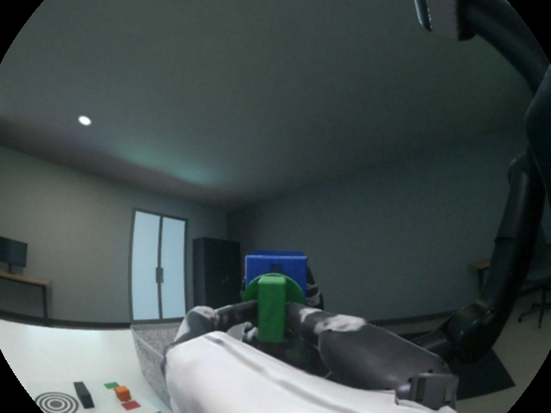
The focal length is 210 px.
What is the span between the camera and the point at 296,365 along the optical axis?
20.6 cm

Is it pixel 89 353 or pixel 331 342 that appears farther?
pixel 89 353

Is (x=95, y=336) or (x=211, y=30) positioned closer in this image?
(x=95, y=336)

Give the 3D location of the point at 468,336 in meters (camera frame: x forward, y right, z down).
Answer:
(0.179, 0.284, 0.192)

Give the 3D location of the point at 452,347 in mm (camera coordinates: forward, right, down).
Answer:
(192, 266, 212)

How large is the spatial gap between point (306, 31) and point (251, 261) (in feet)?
5.677

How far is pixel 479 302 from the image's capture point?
0.211 m

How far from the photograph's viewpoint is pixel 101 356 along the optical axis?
0.361 metres

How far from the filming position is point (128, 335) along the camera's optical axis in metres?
0.617

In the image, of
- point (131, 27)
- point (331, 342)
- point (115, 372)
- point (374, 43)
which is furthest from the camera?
point (374, 43)

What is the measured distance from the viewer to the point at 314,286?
24.5 cm

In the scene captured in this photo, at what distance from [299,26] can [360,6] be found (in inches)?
19.31

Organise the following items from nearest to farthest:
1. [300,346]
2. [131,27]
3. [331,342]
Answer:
[331,342]
[300,346]
[131,27]

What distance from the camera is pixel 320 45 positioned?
133.9 cm

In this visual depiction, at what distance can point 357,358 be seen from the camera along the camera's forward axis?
0.193ft

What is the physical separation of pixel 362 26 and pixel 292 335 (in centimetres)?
188.5

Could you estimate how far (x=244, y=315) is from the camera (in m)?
0.110

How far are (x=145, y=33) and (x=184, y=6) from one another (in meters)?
0.383

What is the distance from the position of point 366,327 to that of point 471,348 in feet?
1.035

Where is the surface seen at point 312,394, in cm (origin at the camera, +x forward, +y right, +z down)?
(3.4, 0.8, 4.1)

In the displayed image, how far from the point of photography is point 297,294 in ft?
0.439

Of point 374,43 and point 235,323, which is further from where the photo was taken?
point 374,43

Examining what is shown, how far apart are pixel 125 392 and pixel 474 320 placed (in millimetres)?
503
